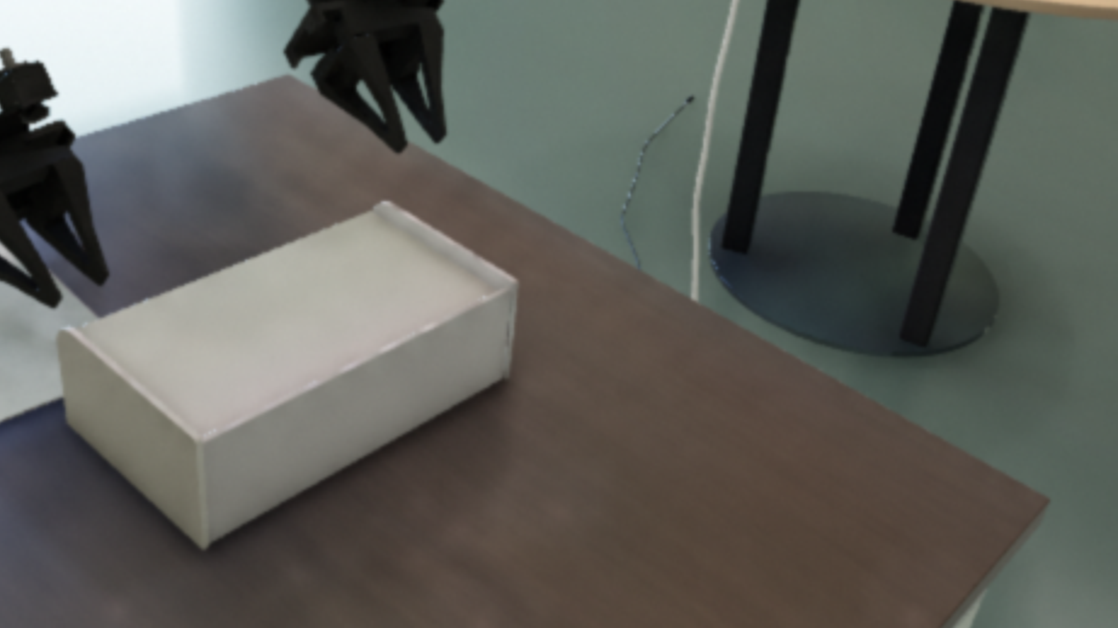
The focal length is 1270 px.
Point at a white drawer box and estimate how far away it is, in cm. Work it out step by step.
Pixel: (241, 347)
Opposite edges: (103, 455), (468, 249)
Size in the image = √((468 - 103)² + (455 - 249)²) = 419 px
Real size ≈ 26.1 cm
Depth = focal length · real size / size in the image = 1270 · 26.1 / 419 = 79.1 cm
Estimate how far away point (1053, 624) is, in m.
1.764
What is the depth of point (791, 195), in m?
2.705
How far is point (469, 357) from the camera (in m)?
0.830
